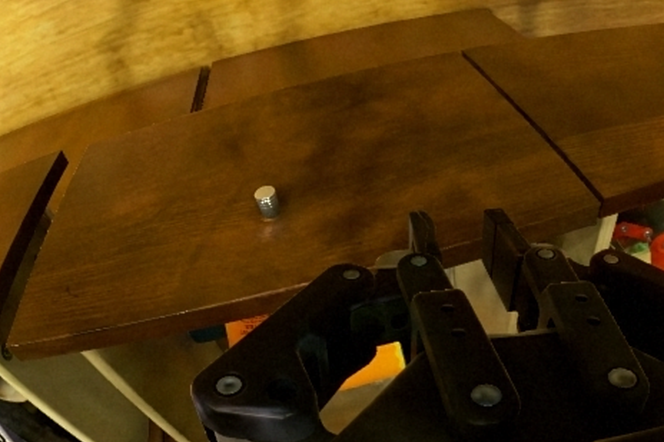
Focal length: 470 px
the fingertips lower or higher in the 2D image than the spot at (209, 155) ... Lower
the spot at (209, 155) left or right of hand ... Left
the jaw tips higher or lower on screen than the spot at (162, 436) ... Higher
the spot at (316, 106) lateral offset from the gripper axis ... Left by 6.9 cm
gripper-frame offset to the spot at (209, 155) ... Left by 14.5 cm, down by 1.2 cm and forward by 16.2 cm
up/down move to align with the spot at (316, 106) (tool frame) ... Up by 1.4 cm
